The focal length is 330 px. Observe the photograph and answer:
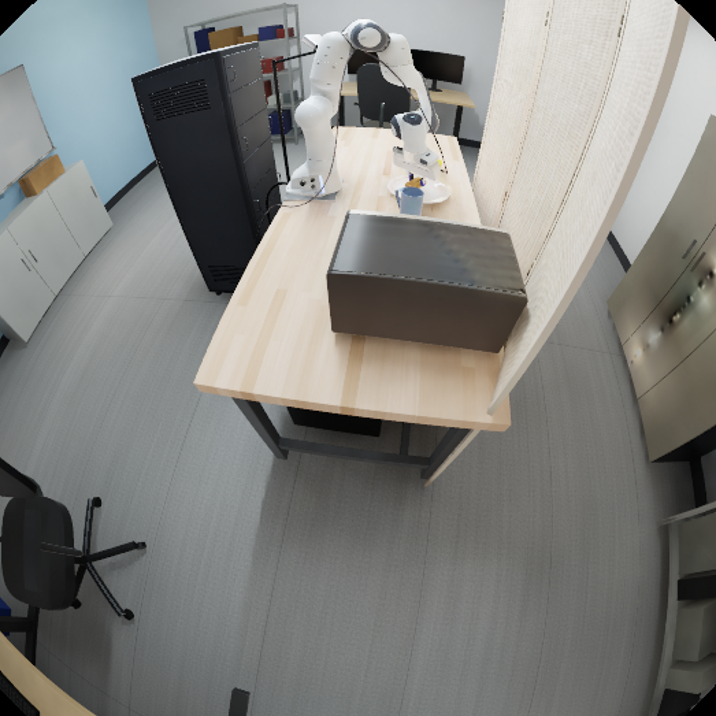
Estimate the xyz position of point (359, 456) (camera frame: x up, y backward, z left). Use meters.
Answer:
(-0.374, -1.226, -0.005)

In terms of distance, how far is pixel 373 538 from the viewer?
1.23 meters

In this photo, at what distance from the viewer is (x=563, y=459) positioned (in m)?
1.39

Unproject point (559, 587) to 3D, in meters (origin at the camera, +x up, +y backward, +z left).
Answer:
(-1.028, -1.049, -0.908)

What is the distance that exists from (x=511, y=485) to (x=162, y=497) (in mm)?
1635

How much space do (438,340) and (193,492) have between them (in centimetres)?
127.8

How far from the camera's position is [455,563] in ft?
3.82

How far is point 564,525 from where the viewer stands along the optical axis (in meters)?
1.21

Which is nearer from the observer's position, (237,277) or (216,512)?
(216,512)

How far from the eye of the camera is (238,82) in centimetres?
95.6

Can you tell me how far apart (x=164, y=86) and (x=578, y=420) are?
8.214 ft

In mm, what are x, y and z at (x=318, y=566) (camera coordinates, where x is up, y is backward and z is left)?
(-847, -1167, 161)

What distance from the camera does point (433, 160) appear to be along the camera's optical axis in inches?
40.56

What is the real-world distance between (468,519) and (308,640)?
33.44 inches

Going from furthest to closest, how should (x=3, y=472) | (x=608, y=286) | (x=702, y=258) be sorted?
(x=608, y=286) > (x=702, y=258) > (x=3, y=472)

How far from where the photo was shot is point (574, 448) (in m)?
1.42

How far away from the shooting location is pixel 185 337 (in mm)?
1803

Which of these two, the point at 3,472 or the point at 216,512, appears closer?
the point at 3,472

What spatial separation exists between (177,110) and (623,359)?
2804 millimetres

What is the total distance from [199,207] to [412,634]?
213.5 centimetres

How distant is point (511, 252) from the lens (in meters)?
0.68

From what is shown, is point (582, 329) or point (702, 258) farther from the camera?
point (582, 329)

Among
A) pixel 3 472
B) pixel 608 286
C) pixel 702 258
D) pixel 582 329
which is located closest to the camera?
pixel 3 472
